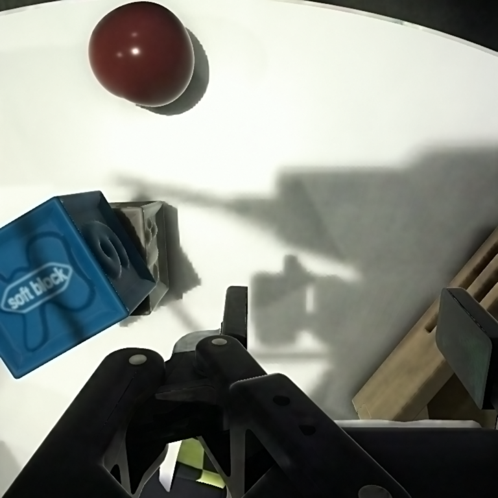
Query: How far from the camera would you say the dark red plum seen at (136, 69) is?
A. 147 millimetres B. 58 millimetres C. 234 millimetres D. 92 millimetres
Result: C
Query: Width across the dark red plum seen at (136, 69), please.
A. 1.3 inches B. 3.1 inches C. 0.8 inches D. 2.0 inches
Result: D
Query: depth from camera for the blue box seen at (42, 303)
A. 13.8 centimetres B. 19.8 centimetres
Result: B
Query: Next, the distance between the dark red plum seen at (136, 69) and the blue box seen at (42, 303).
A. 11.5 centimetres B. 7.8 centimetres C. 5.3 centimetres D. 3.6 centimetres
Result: A
